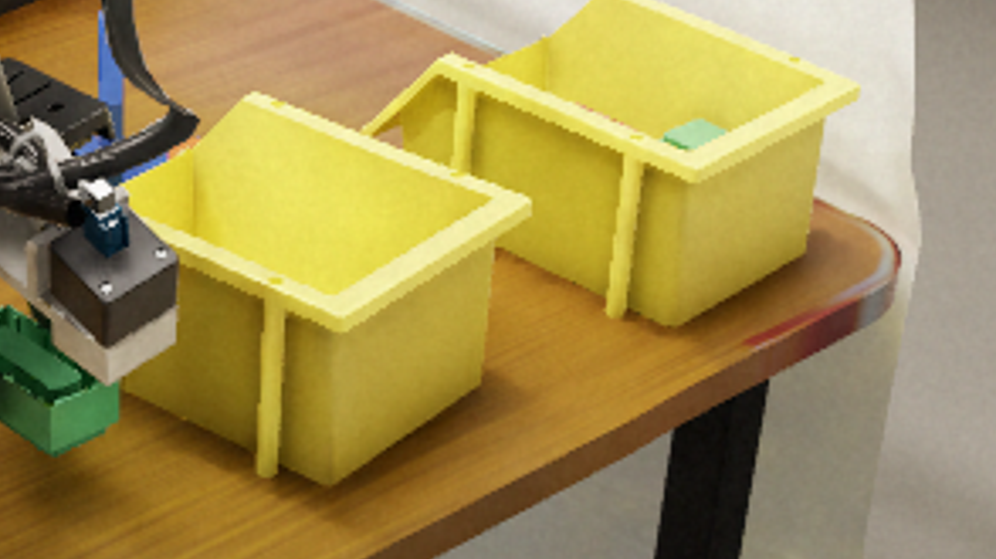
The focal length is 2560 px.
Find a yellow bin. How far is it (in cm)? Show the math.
Location: (702, 211)
Opposite edges: (424, 72), (808, 229)
Span in pixels = sqrt((808 - 424)^2 + (229 - 72)^2) = 415 px
Real span: about 17.7 cm
Depth = focal length * real span / span in pixels = 2560 * 17.7 / 415 = 109.2 cm
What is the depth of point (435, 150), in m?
1.087
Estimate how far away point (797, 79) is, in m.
1.070
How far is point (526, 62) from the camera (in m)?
1.147
